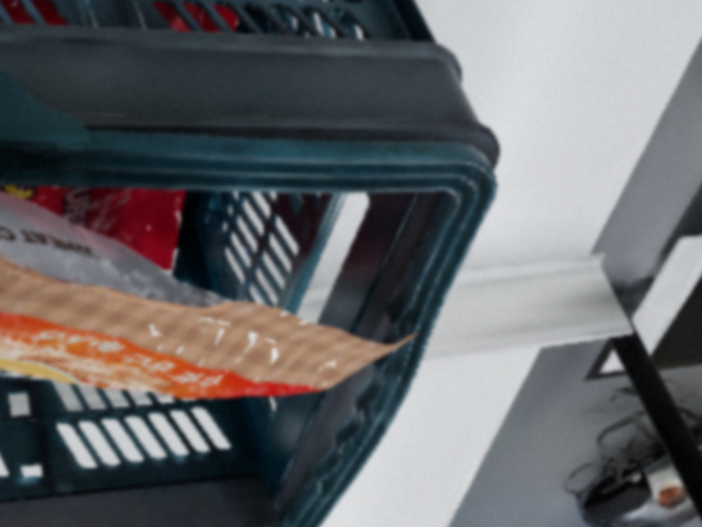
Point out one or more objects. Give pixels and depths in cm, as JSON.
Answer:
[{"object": "white strip", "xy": [483, 308], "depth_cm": 60.2}]

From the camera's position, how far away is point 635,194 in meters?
1.925

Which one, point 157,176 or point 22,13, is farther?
point 22,13

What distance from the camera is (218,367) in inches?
10.97

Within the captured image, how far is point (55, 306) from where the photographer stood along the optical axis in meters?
0.232

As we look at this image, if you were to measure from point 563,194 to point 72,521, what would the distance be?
0.975 ft

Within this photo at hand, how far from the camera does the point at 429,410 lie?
709 mm

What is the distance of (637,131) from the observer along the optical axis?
558 millimetres

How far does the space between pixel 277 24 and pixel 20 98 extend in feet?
0.266

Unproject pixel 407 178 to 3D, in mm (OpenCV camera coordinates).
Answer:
(13, -20, 279)

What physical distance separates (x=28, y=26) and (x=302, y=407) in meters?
0.177

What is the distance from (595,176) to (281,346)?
0.328 metres

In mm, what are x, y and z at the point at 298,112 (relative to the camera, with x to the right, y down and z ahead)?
(-12, -35, 273)

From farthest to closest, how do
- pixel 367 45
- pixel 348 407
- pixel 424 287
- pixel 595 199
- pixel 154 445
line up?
pixel 154 445 > pixel 595 199 > pixel 348 407 > pixel 424 287 > pixel 367 45

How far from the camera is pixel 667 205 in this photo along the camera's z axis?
1.974m

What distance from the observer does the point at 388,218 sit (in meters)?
0.331

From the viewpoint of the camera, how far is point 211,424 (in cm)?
65.3

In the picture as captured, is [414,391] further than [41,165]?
Yes
